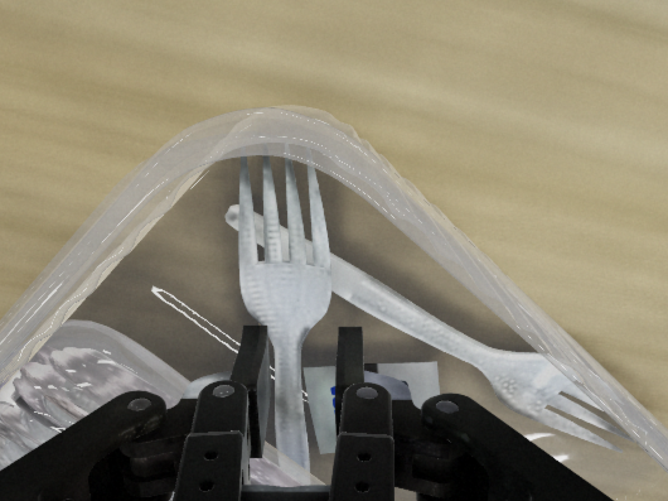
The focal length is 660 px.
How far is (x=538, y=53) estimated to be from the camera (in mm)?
169

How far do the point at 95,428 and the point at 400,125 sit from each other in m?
0.106

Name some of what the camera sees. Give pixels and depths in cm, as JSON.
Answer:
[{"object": "fork", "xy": [265, 283], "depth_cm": 19.5}]

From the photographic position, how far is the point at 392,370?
0.213 meters

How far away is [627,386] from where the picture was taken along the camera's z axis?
22.7 cm

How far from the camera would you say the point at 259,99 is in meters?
0.174

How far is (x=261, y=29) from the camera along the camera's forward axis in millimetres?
165

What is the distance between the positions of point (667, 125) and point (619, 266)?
4.5 cm

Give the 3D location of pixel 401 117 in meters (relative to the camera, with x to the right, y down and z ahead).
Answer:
(0.018, -0.036, 0.177)

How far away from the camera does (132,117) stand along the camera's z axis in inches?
6.92

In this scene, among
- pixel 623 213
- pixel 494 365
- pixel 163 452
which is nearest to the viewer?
pixel 163 452

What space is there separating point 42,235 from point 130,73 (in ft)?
0.190

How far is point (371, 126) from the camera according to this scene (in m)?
0.178

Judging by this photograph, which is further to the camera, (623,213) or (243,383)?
(623,213)

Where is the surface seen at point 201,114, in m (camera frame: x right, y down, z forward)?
(-0.036, -0.036, 0.176)

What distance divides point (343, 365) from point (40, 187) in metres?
0.099

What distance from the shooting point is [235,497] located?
0.119 m

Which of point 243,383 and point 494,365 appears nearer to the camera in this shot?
point 243,383
